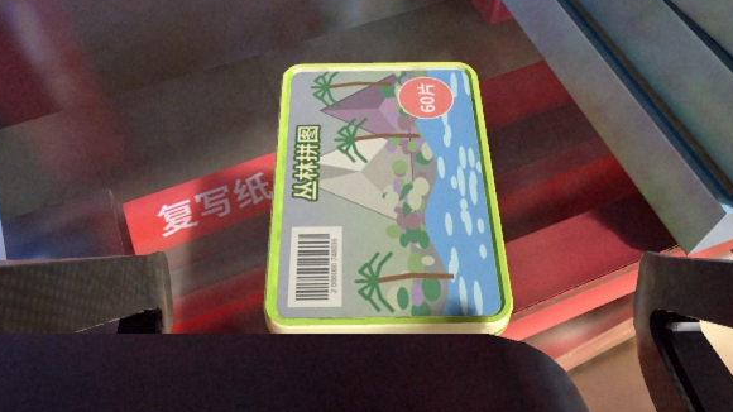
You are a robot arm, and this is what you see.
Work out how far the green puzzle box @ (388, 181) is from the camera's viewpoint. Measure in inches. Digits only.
7.1
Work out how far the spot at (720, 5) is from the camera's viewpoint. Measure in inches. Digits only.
6.3
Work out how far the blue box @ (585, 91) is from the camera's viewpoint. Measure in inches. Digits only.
8.4
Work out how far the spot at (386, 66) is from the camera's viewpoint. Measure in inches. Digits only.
8.1
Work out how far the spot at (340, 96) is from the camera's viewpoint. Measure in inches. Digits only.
7.8
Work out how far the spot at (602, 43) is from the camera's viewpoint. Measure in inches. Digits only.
8.0
